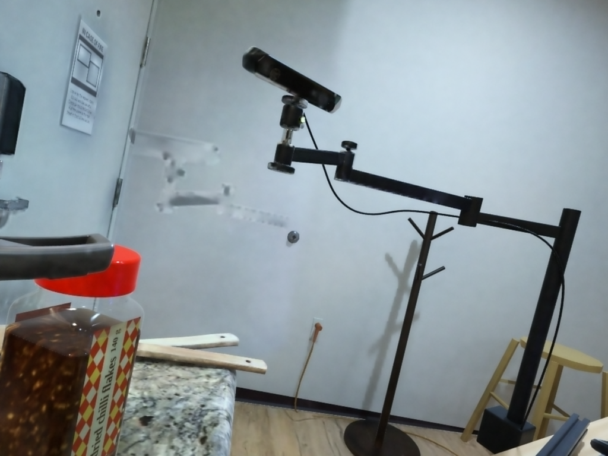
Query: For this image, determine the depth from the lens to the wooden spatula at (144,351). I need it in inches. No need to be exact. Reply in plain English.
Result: Looks like 16 inches.
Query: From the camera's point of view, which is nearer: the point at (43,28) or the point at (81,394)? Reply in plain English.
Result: That would be the point at (81,394).
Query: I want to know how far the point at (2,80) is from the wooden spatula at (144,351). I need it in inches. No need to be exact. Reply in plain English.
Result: 30 inches or so.
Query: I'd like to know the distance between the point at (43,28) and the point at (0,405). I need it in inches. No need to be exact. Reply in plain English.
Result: Somewhere around 41 inches.
